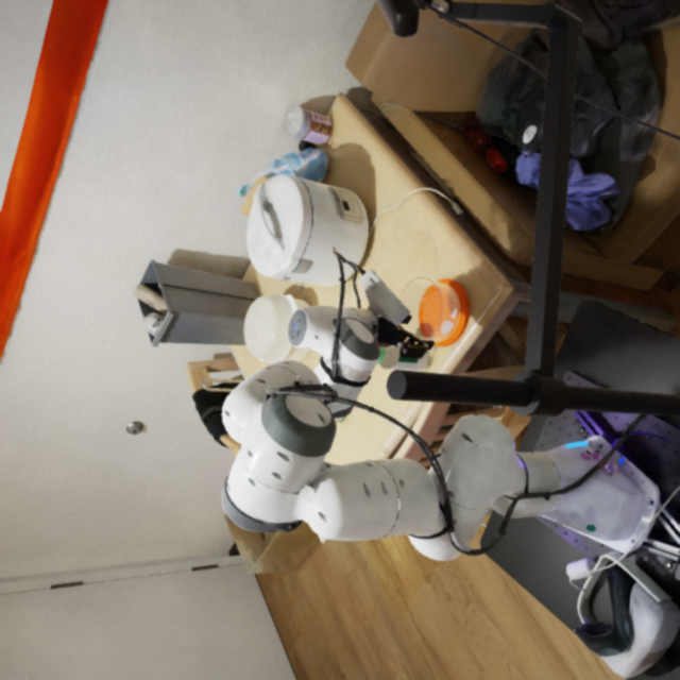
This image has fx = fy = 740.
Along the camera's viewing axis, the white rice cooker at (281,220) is 1.90 meters out.
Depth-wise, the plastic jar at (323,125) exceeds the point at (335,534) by 1.13 meters.
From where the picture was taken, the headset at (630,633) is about 1.26 meters away.
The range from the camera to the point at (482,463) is 1.12 meters.
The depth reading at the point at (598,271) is 1.86 meters.
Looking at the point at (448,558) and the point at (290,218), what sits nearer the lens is the point at (448,558).
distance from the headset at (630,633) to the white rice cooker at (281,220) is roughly 1.21 meters
